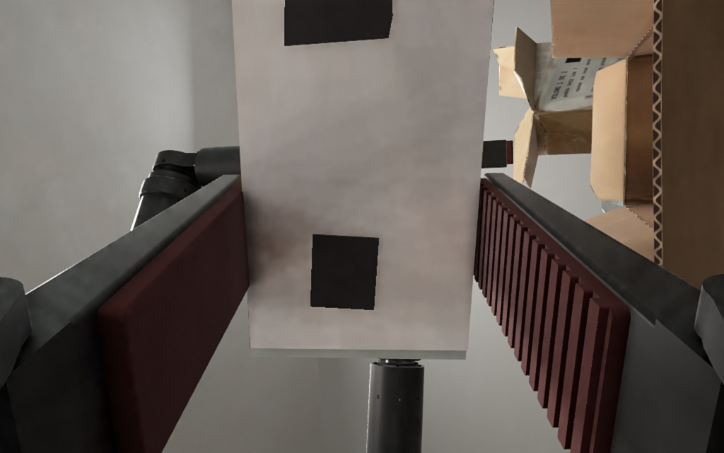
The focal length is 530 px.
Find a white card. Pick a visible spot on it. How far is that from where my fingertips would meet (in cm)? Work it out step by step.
Where the fingertips would meet: pixel (363, 221), depth: about 12.5 cm
White card: pixel (372, 83), depth: about 10.3 cm
Ahead = object depth - fingertip depth = 10.3 - 12.5 = -2.2 cm
Right of the fingertips: about 0.2 cm
Down from the fingertips: about -2.7 cm
Distance = sqrt(ahead^2 + right^2 + down^2) = sqrt((-2.2)^2 + 0.2^2 + (-2.7)^2) = 3.5 cm
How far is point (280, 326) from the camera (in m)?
0.118
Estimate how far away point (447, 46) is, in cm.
10.1
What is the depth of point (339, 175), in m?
0.108
